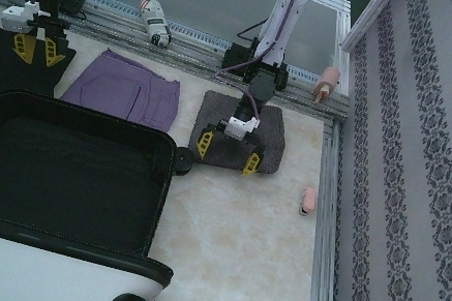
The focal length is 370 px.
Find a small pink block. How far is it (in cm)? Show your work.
Position in the image: (310, 192)
Endpoints: (305, 216), (310, 187)
Span in the image = sqrt((310 - 305)^2 + (216 - 187)^2) = 29 px
Physical span: about 7.2 cm
Depth = focal length * physical span / span in the image = 370 * 7.2 / 29 = 91.9 cm
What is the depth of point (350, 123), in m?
1.127
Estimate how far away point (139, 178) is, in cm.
81.9
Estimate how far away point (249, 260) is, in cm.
82.5
